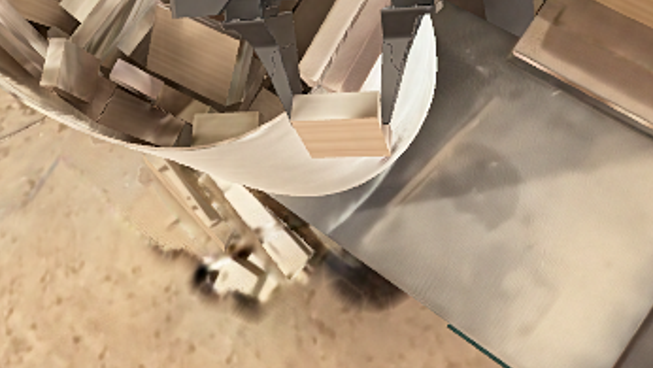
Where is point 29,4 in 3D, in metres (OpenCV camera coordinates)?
(-0.302, -0.182, 0.696)

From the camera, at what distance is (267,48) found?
1.352 feet

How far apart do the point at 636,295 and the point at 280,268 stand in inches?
42.86

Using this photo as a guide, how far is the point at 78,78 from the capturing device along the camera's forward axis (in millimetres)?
603

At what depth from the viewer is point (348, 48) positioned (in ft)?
1.65

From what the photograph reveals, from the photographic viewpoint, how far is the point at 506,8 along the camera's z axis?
48.47 inches

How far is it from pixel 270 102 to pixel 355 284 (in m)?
1.07

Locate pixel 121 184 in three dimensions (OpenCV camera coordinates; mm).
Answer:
(-561, -1, 1916)

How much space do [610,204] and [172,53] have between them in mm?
497

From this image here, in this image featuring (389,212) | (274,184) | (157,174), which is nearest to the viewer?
(274,184)

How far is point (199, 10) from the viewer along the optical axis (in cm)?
39.8

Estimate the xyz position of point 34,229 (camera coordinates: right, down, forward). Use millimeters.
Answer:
(-824, 127, 1977)

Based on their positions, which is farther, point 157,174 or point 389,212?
point 157,174

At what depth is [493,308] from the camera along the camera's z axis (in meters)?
0.80

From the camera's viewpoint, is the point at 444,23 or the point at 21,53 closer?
the point at 21,53

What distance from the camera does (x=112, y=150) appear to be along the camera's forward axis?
1948 millimetres

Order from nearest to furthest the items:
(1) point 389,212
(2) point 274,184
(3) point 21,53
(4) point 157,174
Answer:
1. (3) point 21,53
2. (2) point 274,184
3. (1) point 389,212
4. (4) point 157,174

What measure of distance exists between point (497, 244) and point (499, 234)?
1.1 centimetres

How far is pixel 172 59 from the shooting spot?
0.66 meters

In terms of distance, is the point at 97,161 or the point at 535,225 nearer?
the point at 535,225

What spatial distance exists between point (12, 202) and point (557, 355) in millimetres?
1714

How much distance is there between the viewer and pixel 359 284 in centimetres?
169.4

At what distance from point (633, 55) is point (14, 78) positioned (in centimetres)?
65.1
